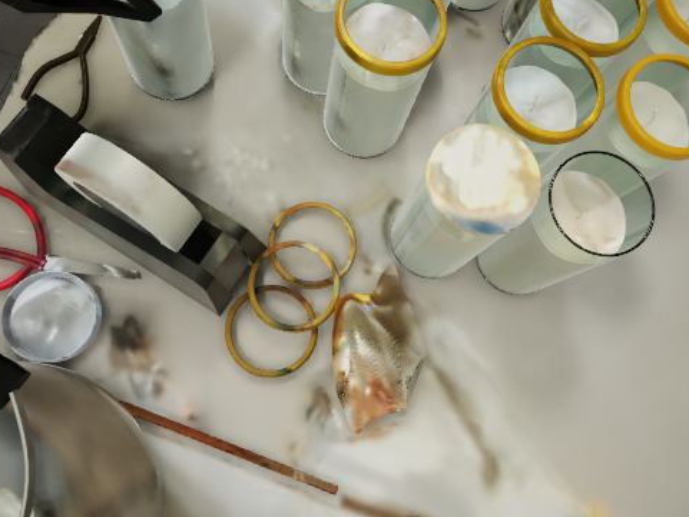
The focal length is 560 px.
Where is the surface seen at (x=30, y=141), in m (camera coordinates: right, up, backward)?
(-0.212, 0.079, -0.384)

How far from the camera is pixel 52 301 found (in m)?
0.443

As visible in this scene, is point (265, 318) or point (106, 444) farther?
point (265, 318)

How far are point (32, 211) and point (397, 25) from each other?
0.317m

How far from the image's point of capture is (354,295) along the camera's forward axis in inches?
17.51

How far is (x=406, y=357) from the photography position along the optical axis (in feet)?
1.468

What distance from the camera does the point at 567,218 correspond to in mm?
380

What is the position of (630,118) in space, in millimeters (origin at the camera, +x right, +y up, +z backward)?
(185, 90, -362)

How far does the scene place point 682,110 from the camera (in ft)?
1.329

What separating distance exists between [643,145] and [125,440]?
403 mm

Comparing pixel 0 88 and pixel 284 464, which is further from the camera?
pixel 0 88

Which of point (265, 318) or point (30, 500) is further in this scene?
point (265, 318)

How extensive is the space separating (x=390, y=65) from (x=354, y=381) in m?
0.234

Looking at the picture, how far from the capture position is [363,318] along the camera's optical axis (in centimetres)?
42.9

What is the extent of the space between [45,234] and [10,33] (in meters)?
0.794

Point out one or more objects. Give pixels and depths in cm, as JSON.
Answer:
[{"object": "lidded candle jar", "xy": [461, 186], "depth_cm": 34.2}]

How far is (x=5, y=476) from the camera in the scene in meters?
0.310

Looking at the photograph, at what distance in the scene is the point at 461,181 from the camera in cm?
34.3
